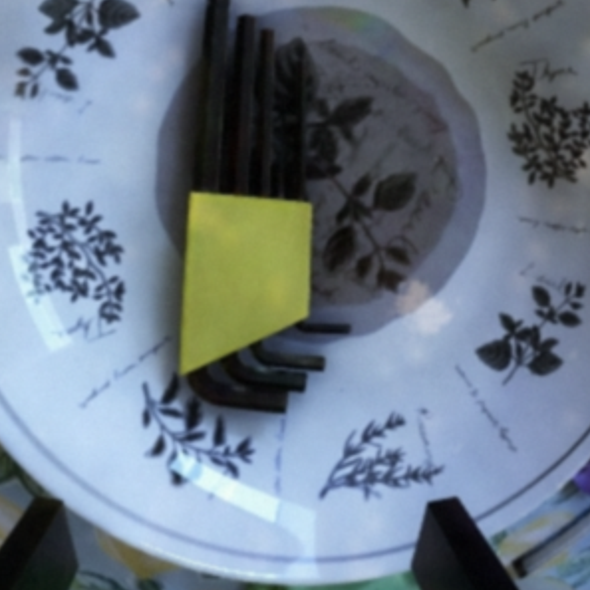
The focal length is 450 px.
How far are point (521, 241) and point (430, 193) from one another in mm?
54

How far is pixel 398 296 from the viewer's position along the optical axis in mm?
205

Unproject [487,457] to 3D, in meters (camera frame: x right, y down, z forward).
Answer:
(0.093, 0.079, 0.193)

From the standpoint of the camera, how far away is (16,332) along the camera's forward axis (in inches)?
6.22

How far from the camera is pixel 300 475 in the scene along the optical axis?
200 millimetres

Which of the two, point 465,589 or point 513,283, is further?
point 513,283

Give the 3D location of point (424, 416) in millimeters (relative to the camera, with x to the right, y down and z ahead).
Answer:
(64, 60, 209)

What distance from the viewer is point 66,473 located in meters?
0.155

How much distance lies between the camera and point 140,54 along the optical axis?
0.165 meters

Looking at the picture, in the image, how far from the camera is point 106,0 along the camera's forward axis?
0.146m

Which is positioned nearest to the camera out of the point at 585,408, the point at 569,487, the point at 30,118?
the point at 30,118

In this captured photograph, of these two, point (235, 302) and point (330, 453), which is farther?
point (330, 453)

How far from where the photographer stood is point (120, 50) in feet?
0.527

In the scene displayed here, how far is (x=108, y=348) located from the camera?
7.29 inches

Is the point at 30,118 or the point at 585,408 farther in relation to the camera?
the point at 585,408

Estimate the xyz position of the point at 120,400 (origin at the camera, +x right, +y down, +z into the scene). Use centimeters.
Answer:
(-7.6, 4.8, 18.4)

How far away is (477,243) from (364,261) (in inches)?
2.25

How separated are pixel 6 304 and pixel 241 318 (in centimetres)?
9.8

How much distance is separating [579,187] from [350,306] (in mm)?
129

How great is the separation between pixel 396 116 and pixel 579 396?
0.157 meters

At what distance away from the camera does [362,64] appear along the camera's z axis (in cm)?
17.9

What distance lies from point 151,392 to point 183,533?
65 mm

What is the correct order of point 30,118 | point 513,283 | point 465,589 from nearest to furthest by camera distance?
point 465,589, point 30,118, point 513,283
